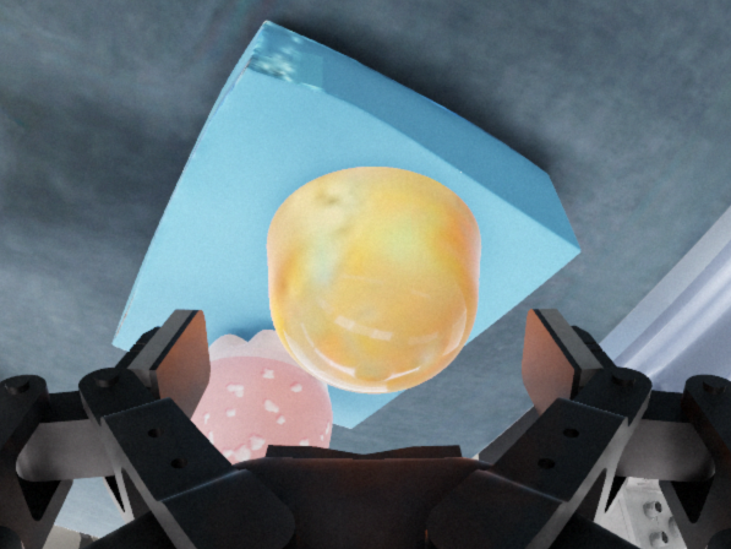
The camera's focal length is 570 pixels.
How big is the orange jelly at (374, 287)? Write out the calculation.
Actual size ≈ 7.0 cm
Edges: (374, 166), (374, 393)
Size in the image = 393 − 166 = 227 px
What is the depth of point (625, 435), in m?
0.083
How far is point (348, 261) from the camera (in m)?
0.157
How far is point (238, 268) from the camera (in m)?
0.210
